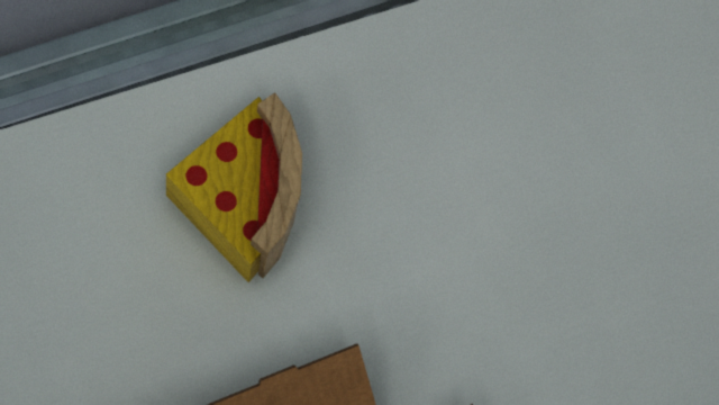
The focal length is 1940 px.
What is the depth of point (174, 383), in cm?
107.4
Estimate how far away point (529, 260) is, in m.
1.116
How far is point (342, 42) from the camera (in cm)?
114.9
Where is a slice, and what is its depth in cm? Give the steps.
Location: (216, 194)
Edges: (203, 235), (302, 152)
Apparent span = √((302 − 203)² + (235 − 152)²) = 129 px
Physical span ≈ 7.6 cm
Distance = focal length × physical span ÷ apparent span = 1940 × 7.6 ÷ 129 = 114.3 cm
